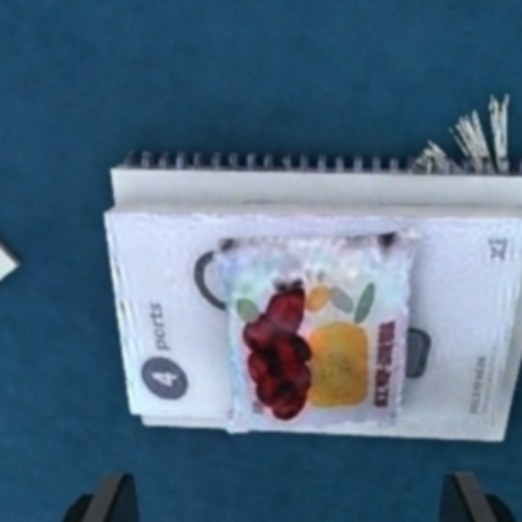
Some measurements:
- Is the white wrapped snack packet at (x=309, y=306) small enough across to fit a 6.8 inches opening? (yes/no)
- yes
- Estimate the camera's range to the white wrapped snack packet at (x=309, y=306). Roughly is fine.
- approximately 9 inches
